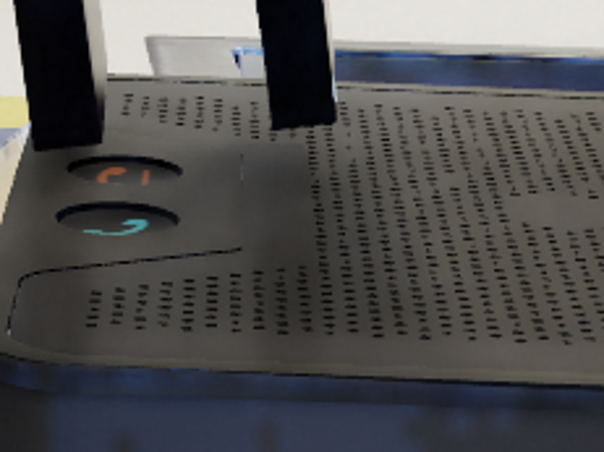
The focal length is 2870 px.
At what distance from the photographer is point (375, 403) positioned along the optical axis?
0.817 ft

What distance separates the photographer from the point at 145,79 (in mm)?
357

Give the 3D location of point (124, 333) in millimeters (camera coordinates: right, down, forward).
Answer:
(-16, 10, 258)

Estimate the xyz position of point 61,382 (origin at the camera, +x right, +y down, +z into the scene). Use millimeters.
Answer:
(-21, 14, 248)

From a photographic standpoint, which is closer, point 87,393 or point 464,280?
point 87,393

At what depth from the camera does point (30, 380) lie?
9.80 inches

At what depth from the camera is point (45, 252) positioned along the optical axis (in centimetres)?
28.1

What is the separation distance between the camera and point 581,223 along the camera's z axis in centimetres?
30.1

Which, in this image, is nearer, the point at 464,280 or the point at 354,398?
the point at 354,398

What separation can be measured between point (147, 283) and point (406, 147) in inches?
2.53

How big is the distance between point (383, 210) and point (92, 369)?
6.2cm

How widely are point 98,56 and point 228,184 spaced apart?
0.022m

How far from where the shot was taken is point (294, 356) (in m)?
0.254

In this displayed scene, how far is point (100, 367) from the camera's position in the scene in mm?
248

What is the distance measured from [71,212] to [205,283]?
0.029 m

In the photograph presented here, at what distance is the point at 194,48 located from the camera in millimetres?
719

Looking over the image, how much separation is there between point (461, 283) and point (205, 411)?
0.128ft

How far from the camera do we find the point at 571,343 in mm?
261

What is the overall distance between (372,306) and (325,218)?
31 mm

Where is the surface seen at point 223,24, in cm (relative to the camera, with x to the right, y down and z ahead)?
(-2.1, -5.3, 76.0)
